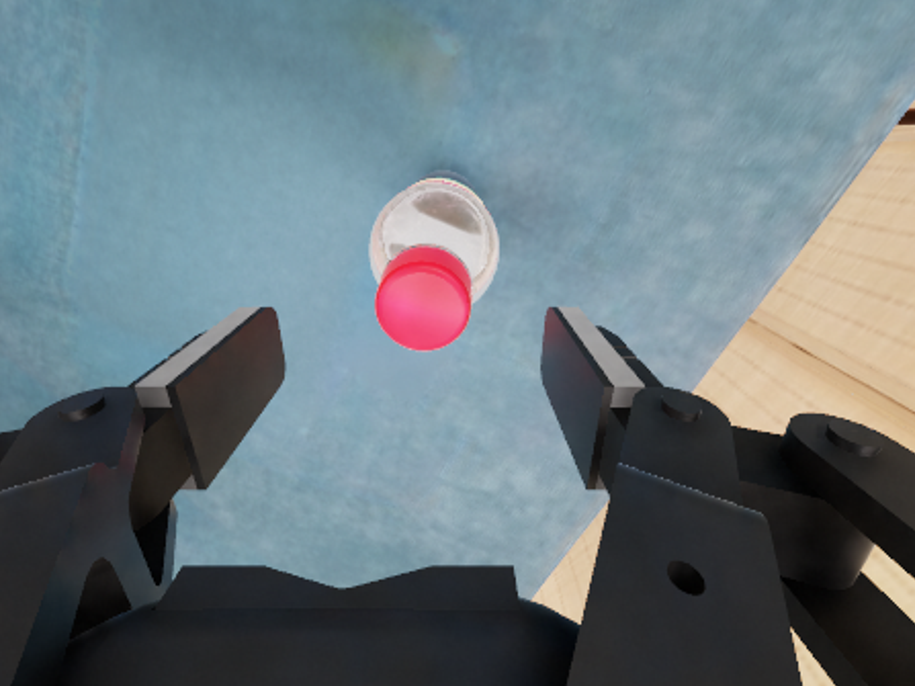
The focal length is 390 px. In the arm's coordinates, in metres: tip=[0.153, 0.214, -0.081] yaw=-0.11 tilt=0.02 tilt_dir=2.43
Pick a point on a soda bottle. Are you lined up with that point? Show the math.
Soda bottle: at (437, 207)
Spot straight below the gripper: (417, 314)
Error right in the image ≈ 0.003 m
Error up in the image ≈ 0.025 m
Image right, in the arm's axes = (cos(yaw), sin(yaw)) = (cos(-0.11), sin(-0.11)) = (0.994, -0.110)
Image up, in the arm's axes = (-sin(yaw), cos(yaw)) = (0.110, 0.994)
Move = error right × image right + error up × image up = 0.003 × (0.994, -0.110) + 0.025 × (0.110, 0.994) = (0.006, 0.025) m
Goal = tip + move = (0.153, 0.214) + (0.006, 0.025) = (0.159, 0.239) m
Length of the move = √(0.006² + 0.025²) = 0.026 m
Lined up (within 0.02 m)? 0.026 ≥ 0.02, so no
